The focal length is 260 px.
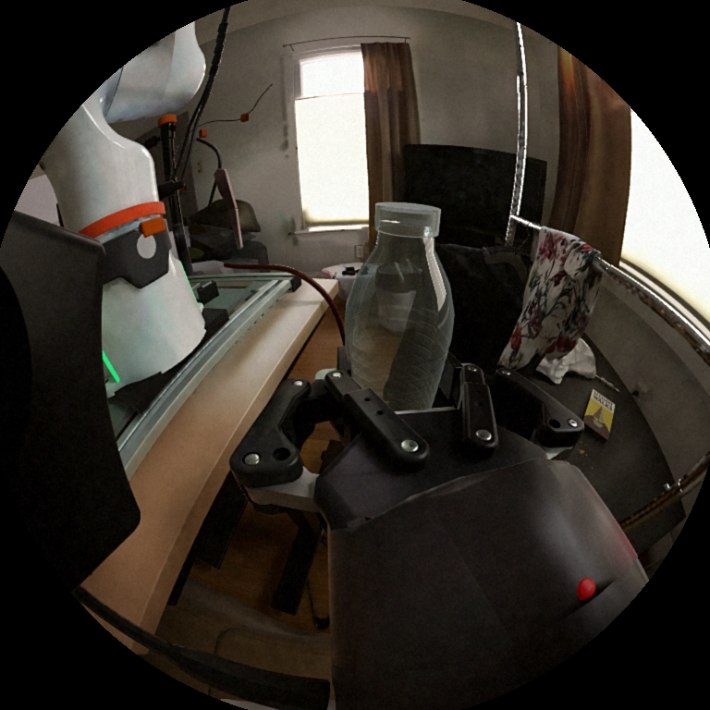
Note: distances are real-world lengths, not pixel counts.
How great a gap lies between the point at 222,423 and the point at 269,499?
175mm

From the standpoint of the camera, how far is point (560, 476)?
33 mm

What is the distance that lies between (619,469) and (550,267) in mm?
555

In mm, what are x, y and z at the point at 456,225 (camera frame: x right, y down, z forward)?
(700, -899, 1516)

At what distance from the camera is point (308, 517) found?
513 millimetres

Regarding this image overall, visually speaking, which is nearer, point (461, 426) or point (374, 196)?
point (461, 426)

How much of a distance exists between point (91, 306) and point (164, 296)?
0.851ft

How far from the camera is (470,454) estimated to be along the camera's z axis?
0.236 ft

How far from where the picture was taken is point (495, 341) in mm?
651

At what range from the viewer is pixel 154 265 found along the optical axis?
0.178 meters

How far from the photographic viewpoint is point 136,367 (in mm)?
188

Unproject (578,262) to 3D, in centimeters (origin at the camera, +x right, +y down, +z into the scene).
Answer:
(38.6, -16.1, 30.1)

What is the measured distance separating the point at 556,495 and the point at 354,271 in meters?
1.932

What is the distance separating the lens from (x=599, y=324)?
1010 millimetres

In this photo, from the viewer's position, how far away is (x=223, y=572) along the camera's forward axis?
560 mm

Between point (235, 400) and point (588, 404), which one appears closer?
point (235, 400)

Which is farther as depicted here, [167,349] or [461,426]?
[167,349]

